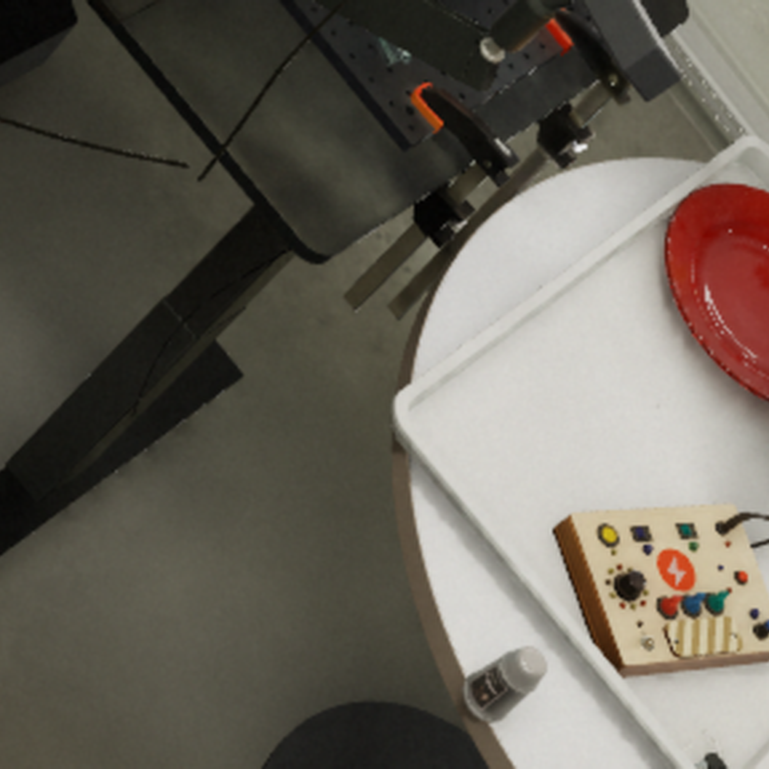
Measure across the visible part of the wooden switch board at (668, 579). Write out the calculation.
Physical span ≈ 15.1 cm
Edges: (661, 507), (679, 672)
Span in pixels = √((679 - 661)² + (672 - 507)²) = 166 px
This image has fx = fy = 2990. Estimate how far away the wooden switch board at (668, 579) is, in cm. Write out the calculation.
Depth = focal length · physical span / span in pixels = 2990 · 15.1 / 166 = 272.0 cm
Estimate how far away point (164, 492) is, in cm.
329.7
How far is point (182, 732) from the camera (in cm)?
315.4
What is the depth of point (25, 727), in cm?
304.2
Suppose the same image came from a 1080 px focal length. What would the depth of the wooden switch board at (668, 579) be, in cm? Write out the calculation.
Depth = focal length · physical span / span in pixels = 1080 · 15.1 / 166 = 98.2 cm
